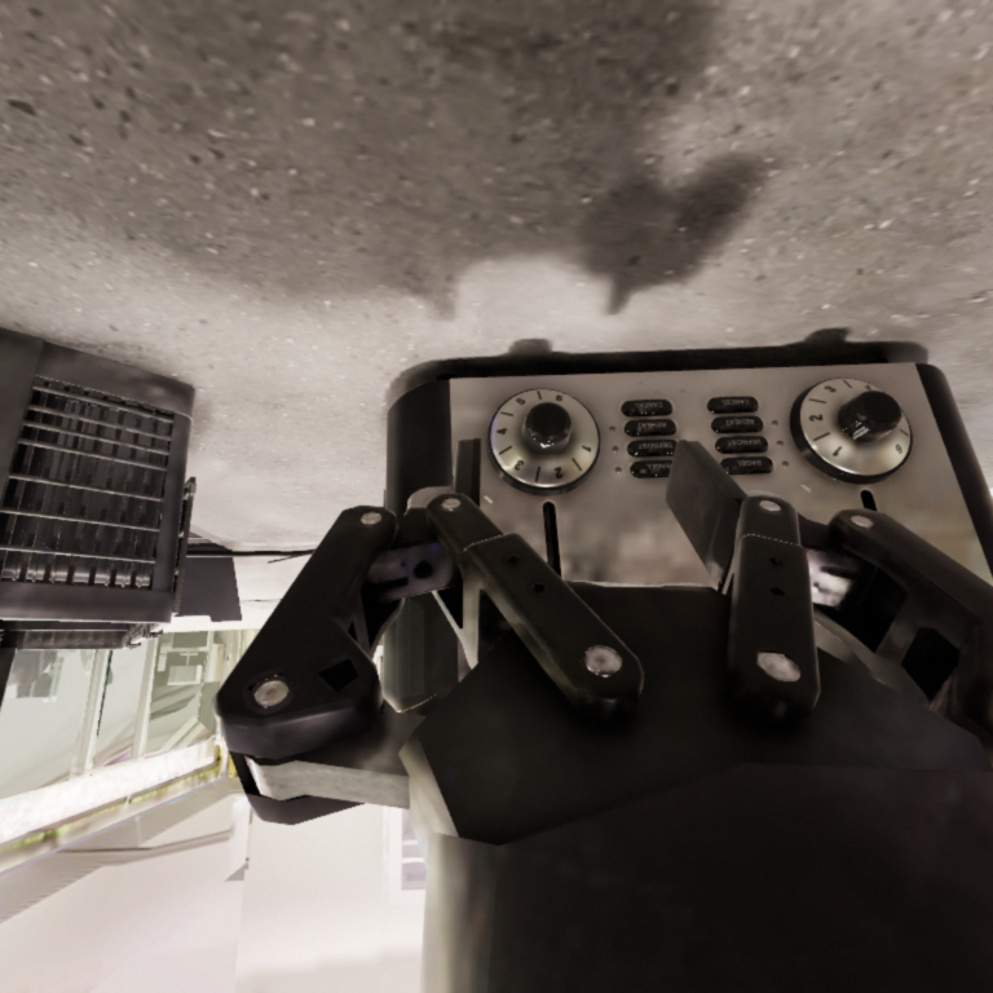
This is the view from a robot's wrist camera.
Input: Left of the end effector or right of it, where's the point at (323, 419)?
Output: left
Input: Work out where to send the fingers, relative to themselves, to reach the point at (939, 281). [inches]
Output: 6.3in right / 1.7in up / 3.0in forward
Input: please estimate depth for the point at (323, 419)
[inches]
Output: approx. 12.1in
